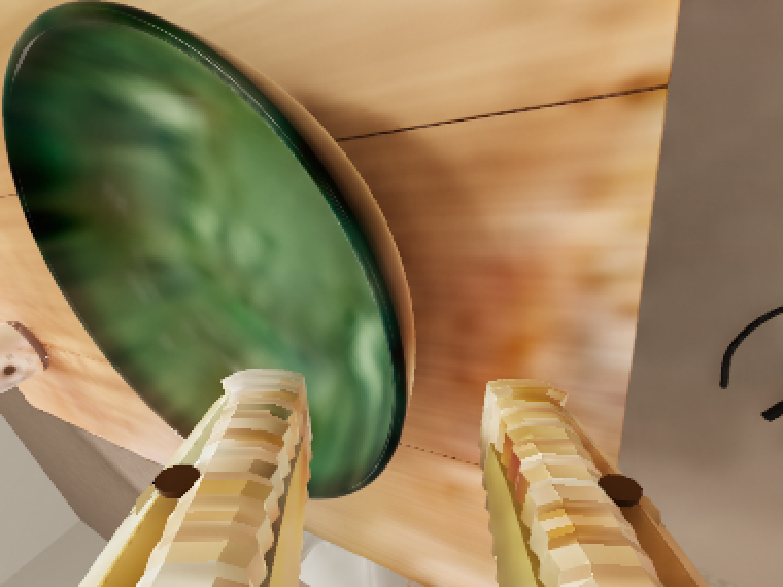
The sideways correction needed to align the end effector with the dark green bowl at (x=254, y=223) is 62 mm left.
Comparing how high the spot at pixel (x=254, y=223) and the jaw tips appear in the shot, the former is higher.
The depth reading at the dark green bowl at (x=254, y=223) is 184 mm.
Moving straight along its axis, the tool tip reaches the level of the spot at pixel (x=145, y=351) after 89 mm.
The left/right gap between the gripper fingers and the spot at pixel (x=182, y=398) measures 116 mm left.
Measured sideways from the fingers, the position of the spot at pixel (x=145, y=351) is 136 mm left.
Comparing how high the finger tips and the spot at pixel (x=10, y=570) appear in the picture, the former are higher.
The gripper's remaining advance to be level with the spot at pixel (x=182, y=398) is 75 mm.
